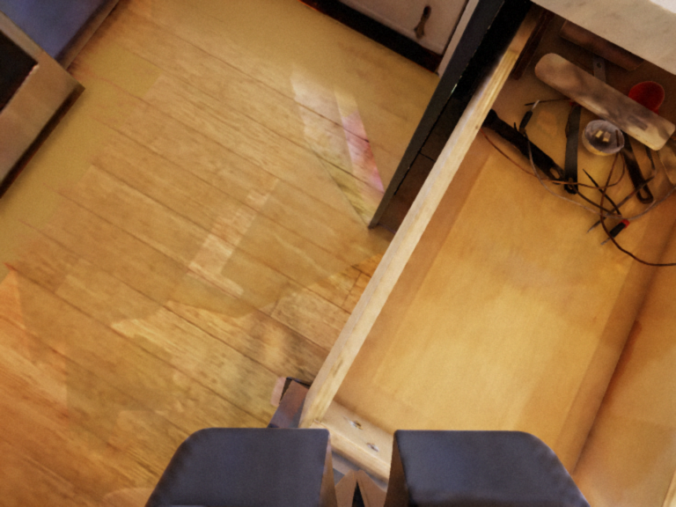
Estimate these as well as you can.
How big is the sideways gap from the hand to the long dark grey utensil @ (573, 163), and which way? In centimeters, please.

right 24.1

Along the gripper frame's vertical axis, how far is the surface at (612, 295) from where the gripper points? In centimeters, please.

down 2.0

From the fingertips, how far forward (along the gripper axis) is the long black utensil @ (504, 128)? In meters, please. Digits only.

0.295

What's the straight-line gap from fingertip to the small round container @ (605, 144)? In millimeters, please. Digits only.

431

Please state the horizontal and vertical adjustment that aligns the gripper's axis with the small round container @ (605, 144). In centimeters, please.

right 27.9, then up 12.9

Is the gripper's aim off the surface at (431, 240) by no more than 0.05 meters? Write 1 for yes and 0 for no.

0

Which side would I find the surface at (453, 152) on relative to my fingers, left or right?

right

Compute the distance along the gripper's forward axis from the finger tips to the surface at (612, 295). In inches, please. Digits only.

9.1

